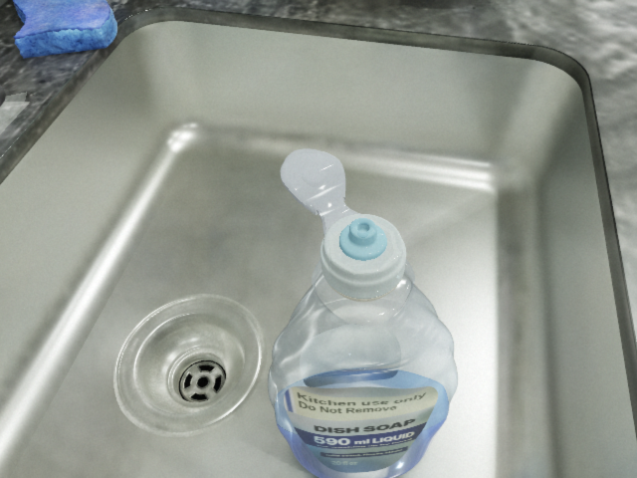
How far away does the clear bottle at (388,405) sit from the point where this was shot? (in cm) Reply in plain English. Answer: It's roughly 25.5 centimetres from the lens.
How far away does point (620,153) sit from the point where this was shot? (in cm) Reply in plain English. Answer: It's roughly 33.4 centimetres from the lens.
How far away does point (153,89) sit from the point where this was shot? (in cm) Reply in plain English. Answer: It's roughly 51.3 centimetres from the lens.
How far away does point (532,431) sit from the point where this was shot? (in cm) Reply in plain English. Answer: It's roughly 35.1 centimetres from the lens.
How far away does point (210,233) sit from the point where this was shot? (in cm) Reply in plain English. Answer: It's roughly 48.8 centimetres from the lens.
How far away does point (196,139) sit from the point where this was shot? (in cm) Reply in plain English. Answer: It's roughly 56.0 centimetres from the lens.
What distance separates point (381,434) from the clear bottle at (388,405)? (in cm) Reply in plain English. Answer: About 4.2 centimetres.
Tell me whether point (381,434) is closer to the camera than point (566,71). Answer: Yes.
